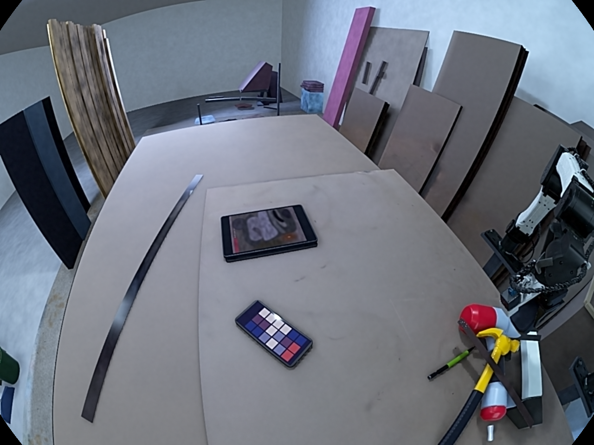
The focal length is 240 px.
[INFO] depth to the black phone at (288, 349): 433mm
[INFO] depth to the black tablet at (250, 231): 673mm
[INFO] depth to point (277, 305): 519mm
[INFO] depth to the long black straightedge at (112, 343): 399mm
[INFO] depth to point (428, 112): 1496mm
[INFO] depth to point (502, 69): 865mm
